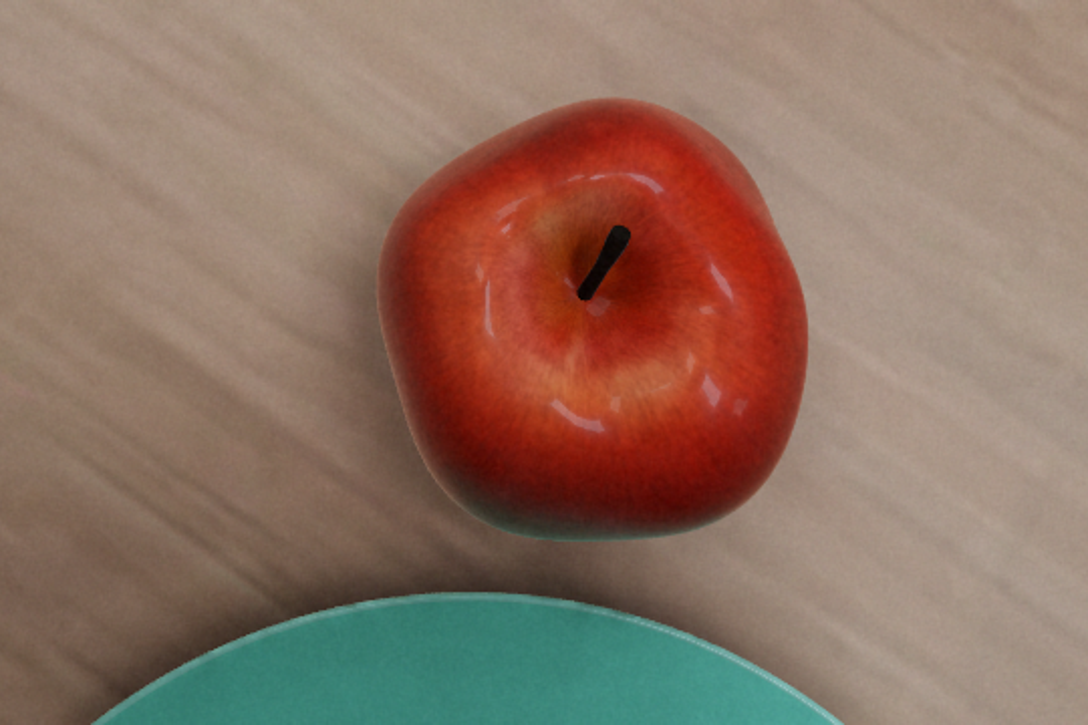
**Question:** How broad is the red apple seen at x=619, y=361?
**Answer:** 6.2 centimetres

**Question:** How far is the red apple seen at x=619, y=361 from where the picture was taken?
**Answer:** 12.7 centimetres

